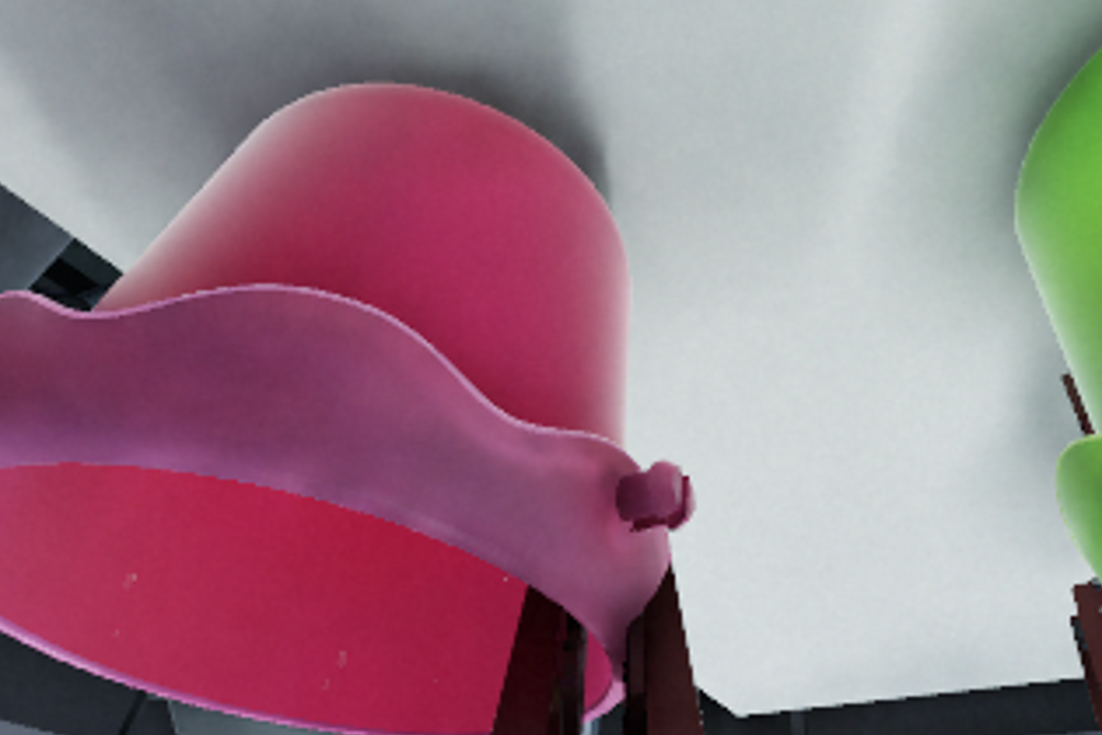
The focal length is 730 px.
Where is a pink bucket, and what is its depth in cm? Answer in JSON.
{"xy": [390, 502], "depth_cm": 7.9}
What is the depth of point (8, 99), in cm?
16.6
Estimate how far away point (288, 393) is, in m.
0.077
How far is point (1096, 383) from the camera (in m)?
0.131
